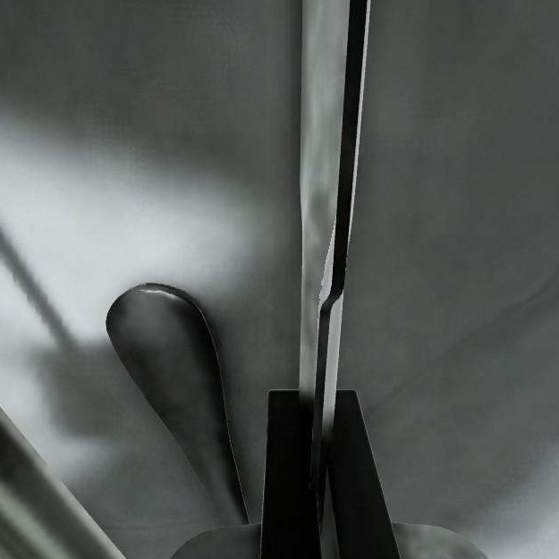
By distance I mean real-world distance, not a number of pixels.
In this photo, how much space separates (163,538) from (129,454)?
37mm

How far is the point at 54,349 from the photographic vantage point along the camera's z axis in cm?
10.4

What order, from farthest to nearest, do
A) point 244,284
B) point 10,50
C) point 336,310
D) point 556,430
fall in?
point 556,430
point 244,284
point 10,50
point 336,310

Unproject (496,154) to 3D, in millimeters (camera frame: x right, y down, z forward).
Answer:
(39, -22, 83)

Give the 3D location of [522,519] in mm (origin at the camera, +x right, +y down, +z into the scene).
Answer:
(70, 69, 135)

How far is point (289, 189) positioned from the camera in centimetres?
8.6

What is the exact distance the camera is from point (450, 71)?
0.251 ft

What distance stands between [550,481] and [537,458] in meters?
0.011

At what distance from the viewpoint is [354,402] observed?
0.080 metres

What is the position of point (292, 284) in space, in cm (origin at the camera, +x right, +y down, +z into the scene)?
(0.3, 0.1, 9.6)

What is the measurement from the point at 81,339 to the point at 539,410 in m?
0.109

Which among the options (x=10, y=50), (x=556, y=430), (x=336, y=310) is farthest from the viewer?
(x=556, y=430)

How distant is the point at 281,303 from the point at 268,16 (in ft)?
0.173

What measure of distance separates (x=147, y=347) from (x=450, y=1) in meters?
0.084

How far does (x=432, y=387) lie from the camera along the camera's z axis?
0.361 feet

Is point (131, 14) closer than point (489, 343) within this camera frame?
Yes

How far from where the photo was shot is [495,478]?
0.413ft

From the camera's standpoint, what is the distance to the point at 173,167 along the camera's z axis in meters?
0.084

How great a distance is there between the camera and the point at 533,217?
0.089 meters

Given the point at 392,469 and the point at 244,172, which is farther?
the point at 392,469

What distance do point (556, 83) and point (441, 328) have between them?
0.166 ft

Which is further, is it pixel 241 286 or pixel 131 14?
pixel 241 286

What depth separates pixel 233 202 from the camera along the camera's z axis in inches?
3.44
